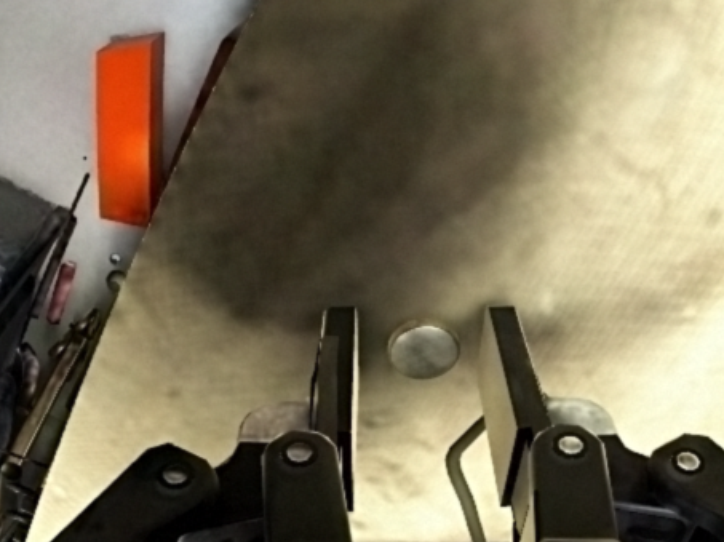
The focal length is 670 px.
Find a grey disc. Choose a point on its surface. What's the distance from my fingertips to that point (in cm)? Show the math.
Where the fingertips would meet: pixel (417, 341), depth ≈ 14.0 cm
Grey disc: pixel (421, 339), depth ≈ 13.6 cm
Forward = object depth - fingertip depth = 13.6 - 14.0 = -0.4 cm
Right of the fingertips ≈ 0.1 cm
Down from the fingertips ≈ -0.1 cm
Total distance = √(forward² + right² + down²) = √((-0.4)² + 0.1² + (-0.1)²) = 0.4 cm
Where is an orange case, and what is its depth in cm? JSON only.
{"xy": [139, 99], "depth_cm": 98.0}
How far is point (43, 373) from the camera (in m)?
1.315
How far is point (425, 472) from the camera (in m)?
0.159
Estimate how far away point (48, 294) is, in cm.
122.7
